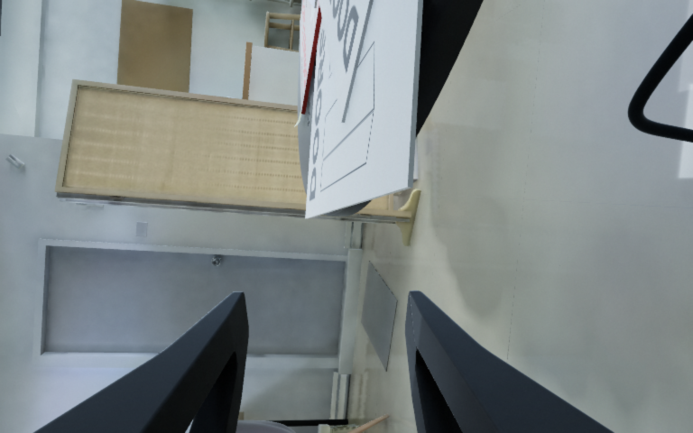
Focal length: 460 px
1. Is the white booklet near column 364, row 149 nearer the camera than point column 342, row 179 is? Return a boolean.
true
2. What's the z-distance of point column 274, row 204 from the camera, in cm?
202.5
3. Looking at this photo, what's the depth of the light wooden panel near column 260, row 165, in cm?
205.1
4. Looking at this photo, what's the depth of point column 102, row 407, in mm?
64
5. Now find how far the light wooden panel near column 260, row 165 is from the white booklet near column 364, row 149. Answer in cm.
187.0
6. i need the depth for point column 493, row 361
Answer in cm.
7.7
